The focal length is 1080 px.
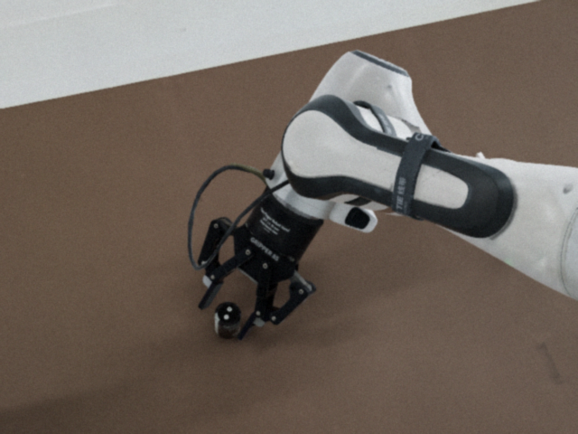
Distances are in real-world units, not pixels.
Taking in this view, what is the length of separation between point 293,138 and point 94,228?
1.316 ft

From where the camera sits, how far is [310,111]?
101.5cm

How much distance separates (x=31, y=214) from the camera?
1.325 metres

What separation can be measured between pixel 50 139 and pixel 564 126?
0.676 m

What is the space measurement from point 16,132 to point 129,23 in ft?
0.738

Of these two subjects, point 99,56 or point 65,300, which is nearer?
point 65,300

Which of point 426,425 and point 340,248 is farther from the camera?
point 340,248

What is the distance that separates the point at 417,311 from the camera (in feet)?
4.260

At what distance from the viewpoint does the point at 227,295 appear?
129.3 cm

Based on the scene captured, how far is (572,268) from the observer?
0.873 meters

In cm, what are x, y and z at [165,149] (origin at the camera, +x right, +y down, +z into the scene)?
(-15.8, -8.6, 138.2)

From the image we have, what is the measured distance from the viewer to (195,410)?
1.226 metres

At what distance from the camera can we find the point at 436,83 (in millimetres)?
1456

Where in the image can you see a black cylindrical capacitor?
[231,319]

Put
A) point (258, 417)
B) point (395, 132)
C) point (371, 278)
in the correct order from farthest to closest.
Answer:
point (371, 278) → point (258, 417) → point (395, 132)

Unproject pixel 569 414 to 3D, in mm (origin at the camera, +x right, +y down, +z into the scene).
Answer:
(326, 229, 1252)

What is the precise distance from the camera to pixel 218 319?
123.0 centimetres

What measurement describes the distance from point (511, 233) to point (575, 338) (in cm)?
44.8
